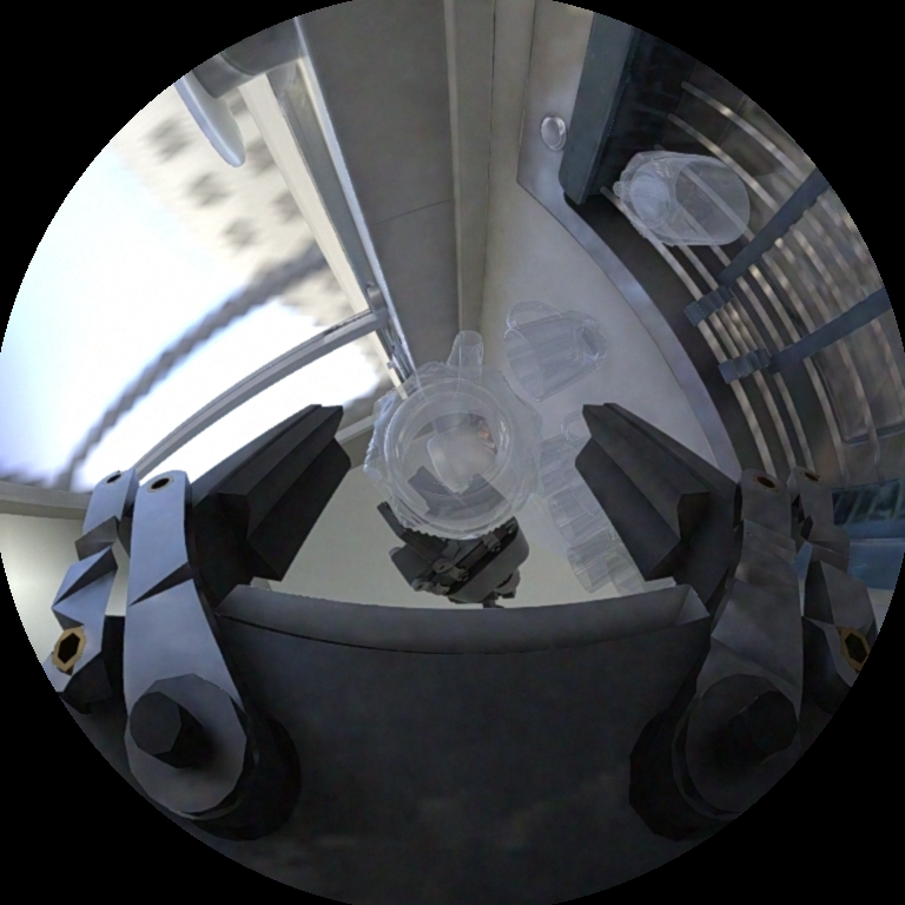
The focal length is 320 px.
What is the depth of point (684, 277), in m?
0.171
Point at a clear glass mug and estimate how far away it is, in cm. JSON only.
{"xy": [476, 471], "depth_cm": 10.2}
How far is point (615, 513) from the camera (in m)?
0.071
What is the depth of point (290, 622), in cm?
2.5
